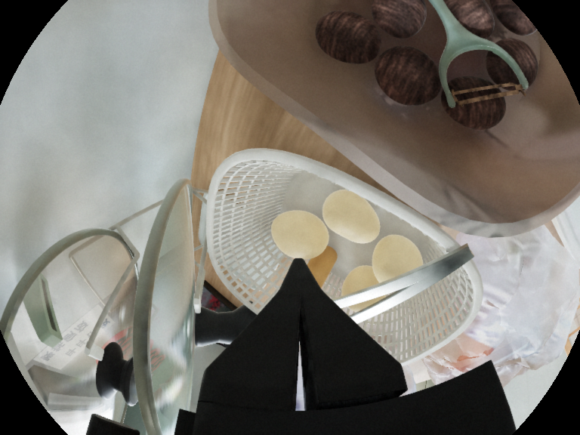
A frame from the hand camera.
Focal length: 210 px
How big is the gap between the gripper tips and the dark brown ball seen at [398, 66] in mm? -> 134 millimetres
How big is the gap between the gripper tips and the white strainer basket seen at [295, 190] in mm? -> 125 millimetres
How big is the gap between the gripper tips and pixel [253, 305] in mm? -> 122 millimetres
